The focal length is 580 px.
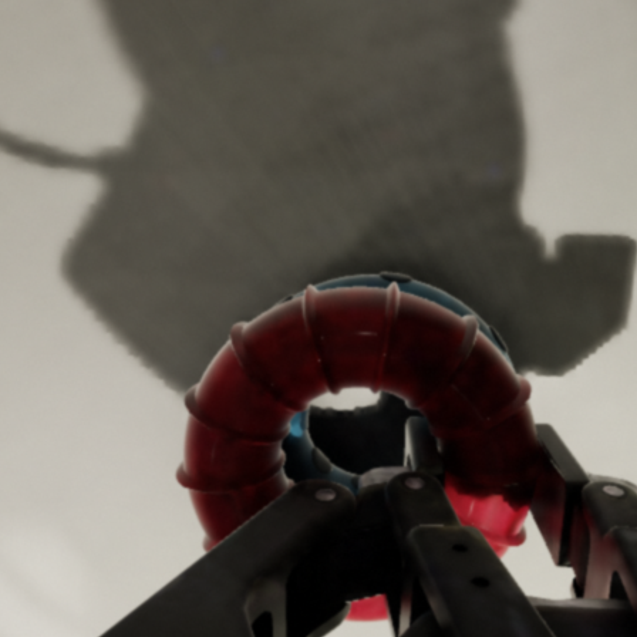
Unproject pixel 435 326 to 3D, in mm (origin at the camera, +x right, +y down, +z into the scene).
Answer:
(28, 2, 136)

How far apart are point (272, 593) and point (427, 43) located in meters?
0.156

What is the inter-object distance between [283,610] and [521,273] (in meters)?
0.132

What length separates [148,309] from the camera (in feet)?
0.674

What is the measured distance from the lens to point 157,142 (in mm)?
191

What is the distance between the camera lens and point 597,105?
173mm

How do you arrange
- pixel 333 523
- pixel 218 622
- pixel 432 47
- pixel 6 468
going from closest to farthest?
pixel 218 622, pixel 333 523, pixel 432 47, pixel 6 468

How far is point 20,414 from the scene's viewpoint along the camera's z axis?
22.1 centimetres

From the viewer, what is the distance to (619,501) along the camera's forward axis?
0.113 metres

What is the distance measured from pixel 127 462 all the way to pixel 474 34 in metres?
0.188

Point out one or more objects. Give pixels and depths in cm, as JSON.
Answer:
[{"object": "red ring", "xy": [424, 360], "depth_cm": 13.4}]

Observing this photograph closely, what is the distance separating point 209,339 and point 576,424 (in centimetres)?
13.3

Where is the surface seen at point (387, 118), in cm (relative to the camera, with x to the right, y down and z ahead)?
(2.2, -6.2, 18.1)

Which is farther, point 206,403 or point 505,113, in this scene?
point 505,113

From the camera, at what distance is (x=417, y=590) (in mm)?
95

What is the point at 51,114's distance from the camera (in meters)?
0.193

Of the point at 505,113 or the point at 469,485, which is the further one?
the point at 505,113

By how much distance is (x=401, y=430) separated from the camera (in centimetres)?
20.6
